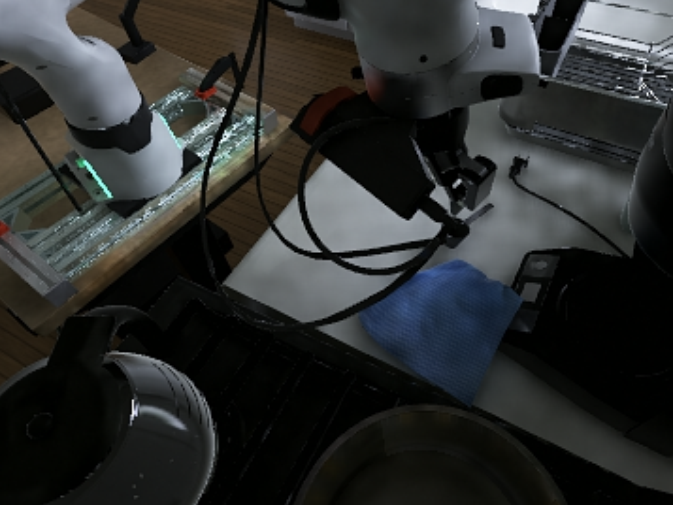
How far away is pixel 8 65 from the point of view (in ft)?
3.83

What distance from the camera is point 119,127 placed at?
0.71 meters

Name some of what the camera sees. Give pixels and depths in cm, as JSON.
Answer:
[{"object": "silver dish rack", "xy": [626, 114], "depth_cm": 55.9}, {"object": "clear glass kettle", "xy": [70, 449], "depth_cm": 30.9}, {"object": "black utensil holder", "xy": [560, 8], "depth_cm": 67.9}, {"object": "blue cloth", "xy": [428, 326], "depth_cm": 50.3}, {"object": "stove grates", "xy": [338, 377], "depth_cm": 47.8}]

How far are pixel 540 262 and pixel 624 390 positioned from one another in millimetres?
165

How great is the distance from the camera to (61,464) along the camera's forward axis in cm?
30.5

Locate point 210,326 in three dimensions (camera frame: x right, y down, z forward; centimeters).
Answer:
(-14.5, 8.7, 55.0)

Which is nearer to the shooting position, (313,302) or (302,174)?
(302,174)

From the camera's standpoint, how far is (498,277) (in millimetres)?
553

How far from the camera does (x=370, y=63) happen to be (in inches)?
12.26

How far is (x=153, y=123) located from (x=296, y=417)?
54.8 cm

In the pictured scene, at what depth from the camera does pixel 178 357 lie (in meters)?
0.53

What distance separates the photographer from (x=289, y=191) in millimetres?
1933

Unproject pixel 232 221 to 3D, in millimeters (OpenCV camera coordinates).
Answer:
(-405, -125, 1863)

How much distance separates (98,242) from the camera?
2.542ft

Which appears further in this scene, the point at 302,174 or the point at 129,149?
the point at 129,149

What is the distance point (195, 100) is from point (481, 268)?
2.347ft

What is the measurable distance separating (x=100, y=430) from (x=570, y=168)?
2.133 feet

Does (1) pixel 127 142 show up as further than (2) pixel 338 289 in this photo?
Yes
